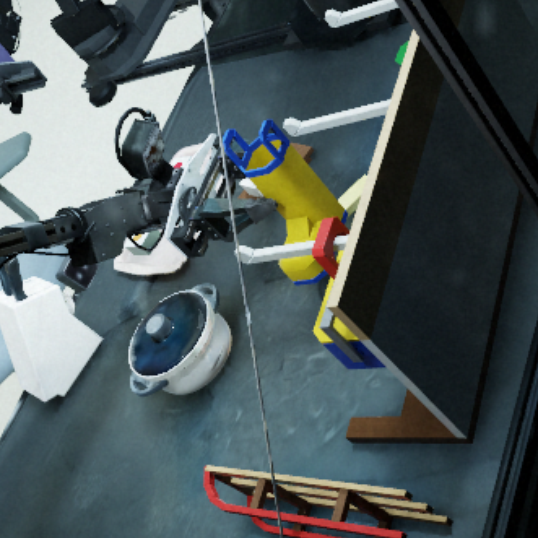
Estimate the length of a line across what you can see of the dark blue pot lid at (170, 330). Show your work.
Physical span ≈ 11.1 cm
Edges: (133, 368), (203, 299)
Span in the image = √((203 − 133)² + (368 − 299)²) = 98 px
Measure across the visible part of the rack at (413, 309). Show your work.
Physical span ≈ 30.0 cm
Edges: (390, 99), (460, 443)
Span in the image = √((460 − 390)² + (443 − 99)²) = 351 px
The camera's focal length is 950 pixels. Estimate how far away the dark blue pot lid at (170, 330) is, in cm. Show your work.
Depth = focal length × physical span ÷ span in the image = 950 × 11.1 ÷ 98 = 107.6 cm
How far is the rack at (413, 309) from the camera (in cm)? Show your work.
Depth = focal length × physical span ÷ span in the image = 950 × 30.0 ÷ 351 = 81.2 cm
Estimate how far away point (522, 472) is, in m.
0.772
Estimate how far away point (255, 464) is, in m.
0.967
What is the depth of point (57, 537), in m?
1.077
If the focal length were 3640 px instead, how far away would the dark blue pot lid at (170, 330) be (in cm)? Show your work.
Depth = focal length × physical span ÷ span in the image = 3640 × 11.1 ÷ 98 = 412.3 cm
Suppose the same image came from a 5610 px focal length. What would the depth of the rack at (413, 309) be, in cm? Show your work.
Depth = focal length × physical span ÷ span in the image = 5610 × 30.0 ÷ 351 = 479.5 cm
